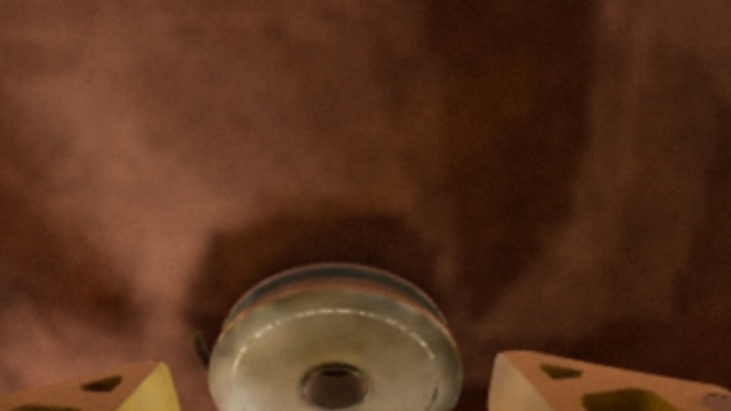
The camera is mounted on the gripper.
Q: Left of the end effector or right of it, where's the surface at (99, 70)?
A: Left
Q: Please state the horizontal and vertical adjustment that aligns the gripper's axis with the surface at (266, 154). Round it.
A: Left: 1 cm, then up: 4 cm
Q: wrist view, fingers at the surface at (99, 70), up or down?
A: Up
